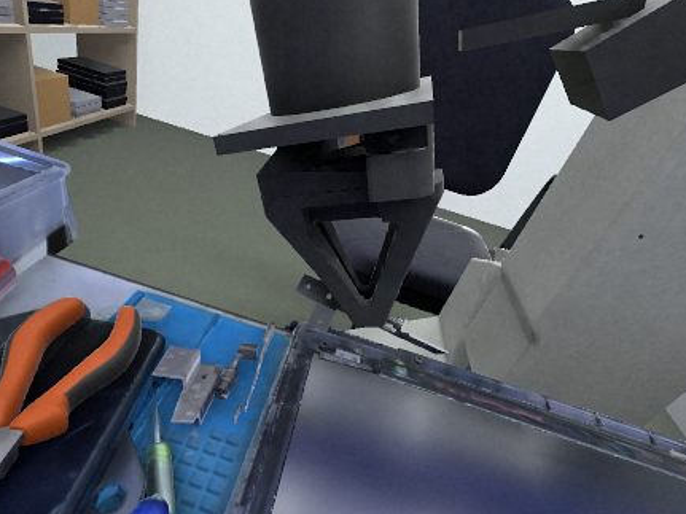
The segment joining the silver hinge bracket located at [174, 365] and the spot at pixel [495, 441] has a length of 7.0 in.
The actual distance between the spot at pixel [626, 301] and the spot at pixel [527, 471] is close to 10.8 in.
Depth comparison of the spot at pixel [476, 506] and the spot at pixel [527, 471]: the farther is the spot at pixel [527, 471].
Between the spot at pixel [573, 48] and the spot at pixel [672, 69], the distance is 1.1 in.
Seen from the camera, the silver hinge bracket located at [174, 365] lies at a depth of 7.4 in.
